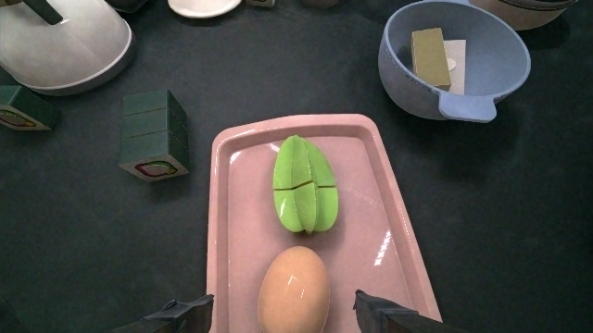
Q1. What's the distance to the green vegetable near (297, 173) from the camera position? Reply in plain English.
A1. Roughly 15 centimeters.

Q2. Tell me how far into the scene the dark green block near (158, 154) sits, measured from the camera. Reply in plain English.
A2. 16 centimeters or so.

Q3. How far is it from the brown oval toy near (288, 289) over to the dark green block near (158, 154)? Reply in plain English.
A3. ~13 centimeters

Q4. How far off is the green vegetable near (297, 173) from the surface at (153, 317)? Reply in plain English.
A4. About 10 centimeters, straight-line.

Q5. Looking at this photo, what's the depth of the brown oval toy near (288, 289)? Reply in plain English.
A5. Estimated at 12 centimeters.

